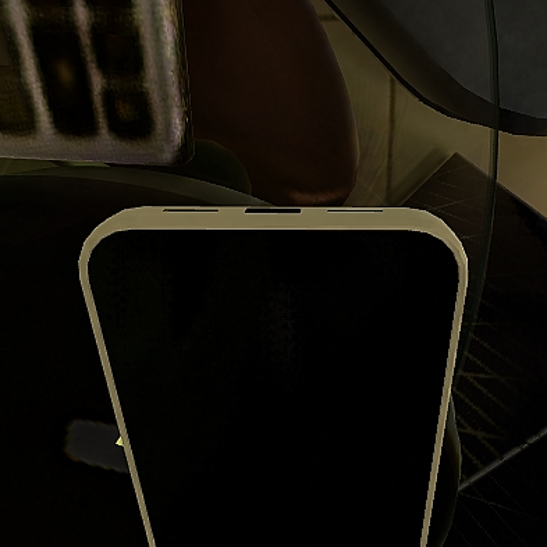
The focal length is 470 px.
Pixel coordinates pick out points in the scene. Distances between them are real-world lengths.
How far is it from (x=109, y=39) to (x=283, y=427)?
0.12 meters

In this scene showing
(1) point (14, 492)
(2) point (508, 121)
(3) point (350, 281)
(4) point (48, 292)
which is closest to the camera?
(3) point (350, 281)

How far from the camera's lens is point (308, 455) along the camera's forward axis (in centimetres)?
11.9

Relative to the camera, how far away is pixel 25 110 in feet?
0.53

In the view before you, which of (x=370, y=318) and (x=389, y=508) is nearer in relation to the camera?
(x=370, y=318)

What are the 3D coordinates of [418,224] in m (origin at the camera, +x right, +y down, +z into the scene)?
(0.029, -0.009, 0.091)

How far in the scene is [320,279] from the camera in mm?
98

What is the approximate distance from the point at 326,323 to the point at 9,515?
0.13 meters

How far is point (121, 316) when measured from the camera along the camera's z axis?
10.7 cm

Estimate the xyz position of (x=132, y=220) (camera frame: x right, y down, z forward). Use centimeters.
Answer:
(-2.7, -1.0, 9.8)

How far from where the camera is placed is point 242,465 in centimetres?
12.2

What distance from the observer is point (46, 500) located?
150mm

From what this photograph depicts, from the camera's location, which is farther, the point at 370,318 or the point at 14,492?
the point at 14,492

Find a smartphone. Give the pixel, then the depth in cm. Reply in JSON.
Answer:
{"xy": [311, 407], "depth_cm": 11.2}

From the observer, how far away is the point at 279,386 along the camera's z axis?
111 mm

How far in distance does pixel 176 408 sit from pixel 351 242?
0.196 feet

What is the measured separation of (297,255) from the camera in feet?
0.32

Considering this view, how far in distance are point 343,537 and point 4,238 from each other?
118 millimetres
